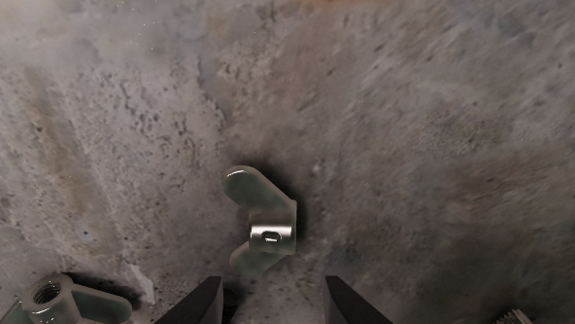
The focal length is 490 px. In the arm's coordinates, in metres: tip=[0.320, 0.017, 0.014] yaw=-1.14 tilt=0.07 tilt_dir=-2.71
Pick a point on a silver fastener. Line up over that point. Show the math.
Silver fastener: at (239, 181)
Going straight down, the gripper lands at: (273, 242)
Gap right in the picture ~ -0.011 m
Gap up in the picture ~ 0.023 m
Picture right, in the arm's axes = (cos(yaw), sin(yaw)) = (cos(-1.14), sin(-1.14)) = (0.418, -0.909)
Picture up, in the arm's axes = (-sin(yaw), cos(yaw)) = (0.909, 0.418)
Move = gap right * picture right + gap up * picture up = -0.011 * (0.418, -0.909) + 0.023 * (0.909, 0.418) = (0.016, 0.020) m
New position = tip + move = (0.320, 0.017) + (0.016, 0.020) = (0.336, 0.037) m
Distance to move = sqrt(0.016**2 + 0.020**2) = 0.026 m
Lined up before the move (within 0.02 m)? 0.026 >= 0.02, so no
